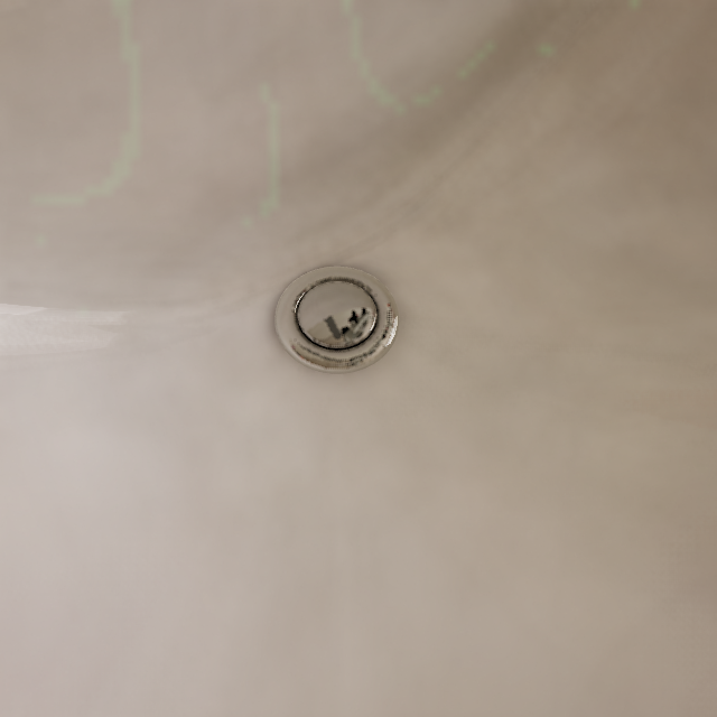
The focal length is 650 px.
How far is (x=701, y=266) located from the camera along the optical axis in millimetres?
250

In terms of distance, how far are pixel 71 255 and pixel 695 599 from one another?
230mm

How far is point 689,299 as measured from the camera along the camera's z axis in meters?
0.25

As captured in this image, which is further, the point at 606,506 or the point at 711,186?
the point at 711,186

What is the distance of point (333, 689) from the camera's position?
0.572 ft

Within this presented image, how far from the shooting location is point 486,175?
0.29 metres

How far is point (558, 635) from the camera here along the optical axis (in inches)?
7.18

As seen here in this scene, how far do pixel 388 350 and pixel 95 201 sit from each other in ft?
0.41

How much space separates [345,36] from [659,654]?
0.722 ft

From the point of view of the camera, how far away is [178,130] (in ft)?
0.74

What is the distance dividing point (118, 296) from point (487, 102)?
17.8 centimetres

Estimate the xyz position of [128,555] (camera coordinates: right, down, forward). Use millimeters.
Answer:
(-71, 60, 199)

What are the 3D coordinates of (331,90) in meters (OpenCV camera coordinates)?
(-0.010, -0.102, 0.247)

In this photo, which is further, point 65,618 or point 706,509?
point 706,509

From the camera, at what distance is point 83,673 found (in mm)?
166

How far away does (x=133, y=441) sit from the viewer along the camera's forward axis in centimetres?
22.9

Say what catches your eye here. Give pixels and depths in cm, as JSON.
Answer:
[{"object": "basin stopper", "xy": [326, 320], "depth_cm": 27.3}]

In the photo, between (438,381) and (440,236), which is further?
(440,236)
